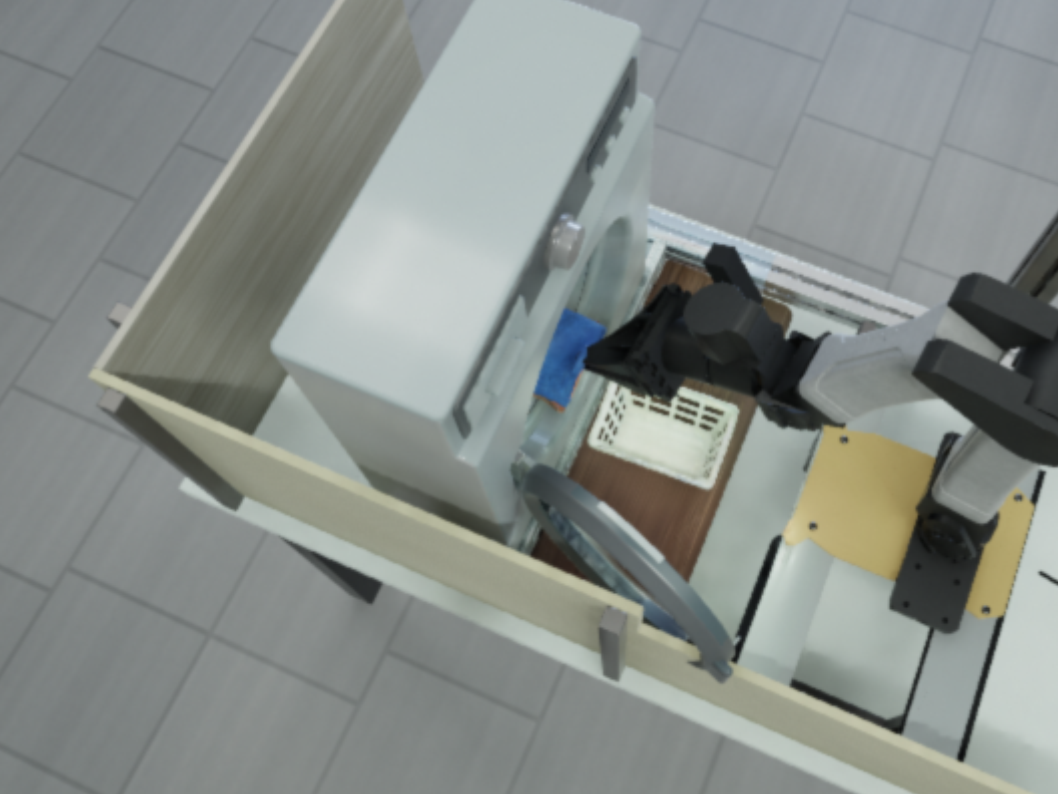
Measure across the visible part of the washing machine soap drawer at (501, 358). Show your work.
Physical size: about 10.1 cm
Edge pixels: (468, 426), (525, 313)
Size in the image = sqrt((525 - 468)^2 + (426 - 313)^2) = 127 px
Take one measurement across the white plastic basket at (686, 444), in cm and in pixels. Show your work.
Physical size: about 14.7 cm
Edge pixels: (601, 404), (727, 450)
Size in the image = sqrt((727 - 601)^2 + (450 - 404)^2) = 134 px
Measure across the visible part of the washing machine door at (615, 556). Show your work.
Physical size: about 25.6 cm
Edge pixels: (523, 464), (732, 673)
Size in the image = sqrt((732 - 523)^2 + (673 - 464)^2) = 296 px
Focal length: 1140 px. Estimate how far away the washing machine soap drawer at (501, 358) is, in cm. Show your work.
Depth = focal length * physical size / size in the image = 1140 * 10.1 / 127 = 90.7 cm
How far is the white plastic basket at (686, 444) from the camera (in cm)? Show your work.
Depth = focal length * physical size / size in the image = 1140 * 14.7 / 134 = 125.1 cm
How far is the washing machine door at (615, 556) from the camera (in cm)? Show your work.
Depth = focal length * physical size / size in the image = 1140 * 25.6 / 296 = 98.6 cm
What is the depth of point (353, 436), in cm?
97.8
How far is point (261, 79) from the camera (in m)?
2.539
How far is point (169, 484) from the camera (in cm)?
216.3
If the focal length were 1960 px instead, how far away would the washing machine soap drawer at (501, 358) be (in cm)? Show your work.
Depth = focal length * physical size / size in the image = 1960 * 10.1 / 127 = 155.9 cm
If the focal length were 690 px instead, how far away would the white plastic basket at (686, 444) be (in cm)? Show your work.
Depth = focal length * physical size / size in the image = 690 * 14.7 / 134 = 75.7 cm
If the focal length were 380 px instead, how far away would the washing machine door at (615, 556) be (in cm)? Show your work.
Depth = focal length * physical size / size in the image = 380 * 25.6 / 296 = 32.9 cm
